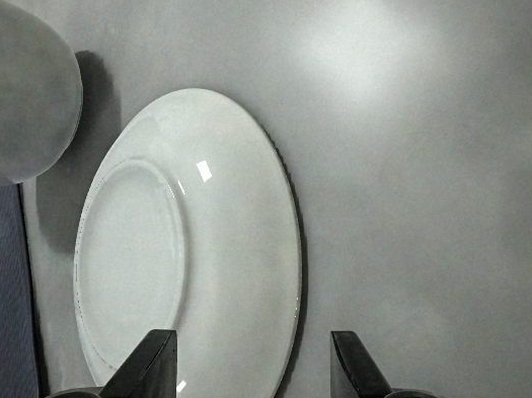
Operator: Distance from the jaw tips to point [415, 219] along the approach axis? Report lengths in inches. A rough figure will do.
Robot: Roughly 1 in
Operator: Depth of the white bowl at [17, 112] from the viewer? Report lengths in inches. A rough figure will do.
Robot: Roughly 10 in
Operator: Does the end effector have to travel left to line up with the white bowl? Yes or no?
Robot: Yes
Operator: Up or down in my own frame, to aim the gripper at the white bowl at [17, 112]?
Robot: Up
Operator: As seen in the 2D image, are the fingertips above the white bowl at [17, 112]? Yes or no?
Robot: No
